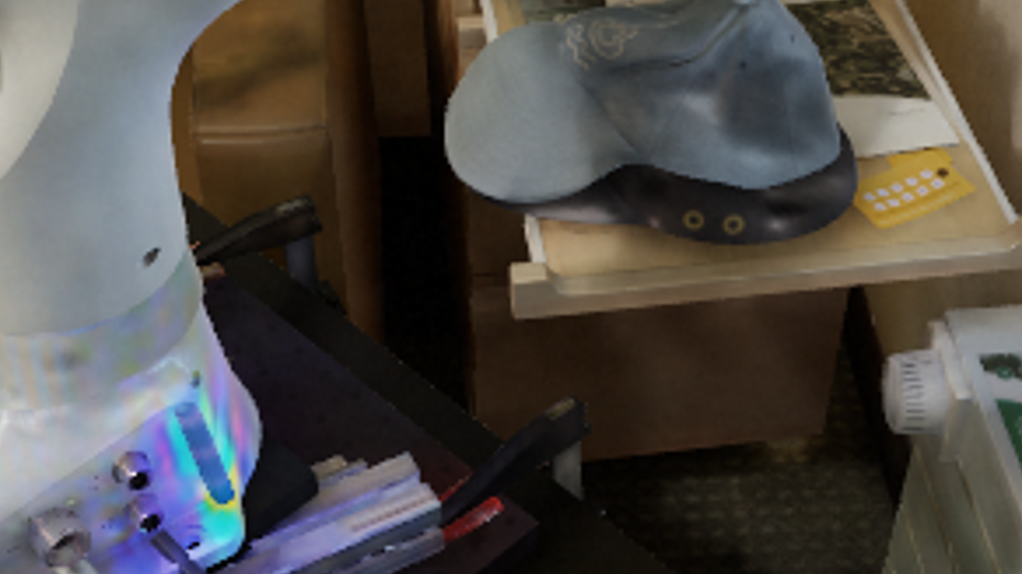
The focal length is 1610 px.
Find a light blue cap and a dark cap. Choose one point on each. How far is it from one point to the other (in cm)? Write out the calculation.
Light blue cap: at (551, 99), depth: about 113.2 cm
Dark cap: at (771, 208), depth: about 111.9 cm
Offset in the image plane: about 17.2 cm
Depth offset = 113.2 - 111.9 = 1.3 cm
Straight-line distance = sqrt(offset in the image plane^2 + depth offset^2) = sqrt(17.2^2 + 1.3^2) = 17.2 cm
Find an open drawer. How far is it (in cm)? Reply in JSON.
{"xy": [586, 253], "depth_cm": 111.4}
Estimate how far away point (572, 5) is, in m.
1.32
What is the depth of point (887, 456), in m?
1.89
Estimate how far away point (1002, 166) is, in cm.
145.2
